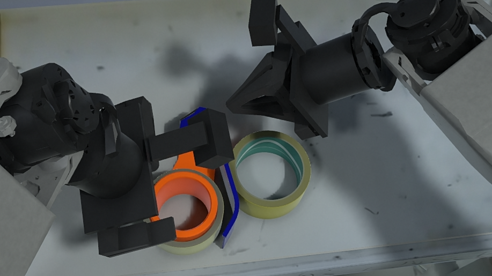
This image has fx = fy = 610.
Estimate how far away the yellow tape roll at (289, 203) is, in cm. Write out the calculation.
True size: about 10.1 cm
Opposite edges: (261, 130), (282, 215)
Apparent size = sqrt((282 - 261)^2 + (215 - 130)^2) = 88 px
Distance from the camera = focal length * true size / apparent size = 610 * 10.1 / 88 = 70.0 cm
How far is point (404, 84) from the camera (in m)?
0.55
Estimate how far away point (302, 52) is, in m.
0.56
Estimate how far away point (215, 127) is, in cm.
49.5
